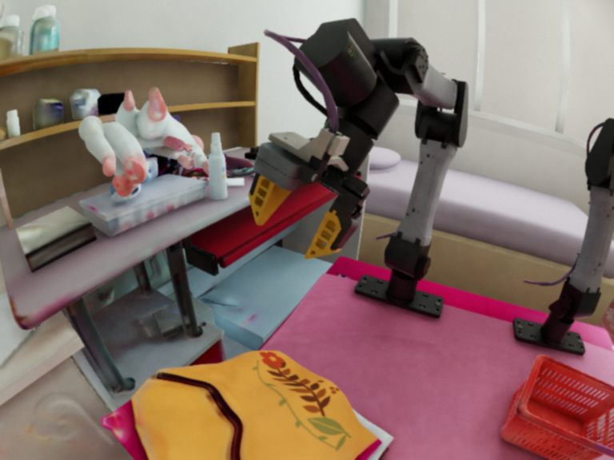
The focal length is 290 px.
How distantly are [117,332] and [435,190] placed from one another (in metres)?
0.738

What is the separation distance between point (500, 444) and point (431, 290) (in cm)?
40.3

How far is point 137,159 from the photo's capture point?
330mm

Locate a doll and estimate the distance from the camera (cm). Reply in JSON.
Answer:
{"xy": [127, 162], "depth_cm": 28.3}

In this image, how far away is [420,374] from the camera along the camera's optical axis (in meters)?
0.411

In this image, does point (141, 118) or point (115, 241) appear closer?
point (115, 241)

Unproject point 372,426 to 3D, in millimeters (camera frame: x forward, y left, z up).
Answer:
(305, -84, -256)

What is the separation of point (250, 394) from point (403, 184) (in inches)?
55.51

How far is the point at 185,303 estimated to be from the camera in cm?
51.6

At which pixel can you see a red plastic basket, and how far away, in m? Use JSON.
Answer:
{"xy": [535, 422], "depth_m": 0.216}

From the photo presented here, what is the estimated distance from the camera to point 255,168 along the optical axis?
0.228 meters

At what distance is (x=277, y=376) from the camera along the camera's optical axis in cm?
32.3

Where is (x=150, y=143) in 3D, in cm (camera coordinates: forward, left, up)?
(48.1, 30.2, 16.8)

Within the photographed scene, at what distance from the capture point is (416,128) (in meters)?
0.494

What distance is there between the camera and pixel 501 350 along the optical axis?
437 millimetres

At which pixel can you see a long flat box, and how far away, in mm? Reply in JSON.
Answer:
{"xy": [178, 189], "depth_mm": 438}

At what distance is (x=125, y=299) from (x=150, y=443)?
1.875 ft

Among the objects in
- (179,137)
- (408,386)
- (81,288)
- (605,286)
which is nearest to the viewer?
(81,288)

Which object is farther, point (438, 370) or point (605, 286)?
point (605, 286)

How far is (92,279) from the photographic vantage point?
0.257m
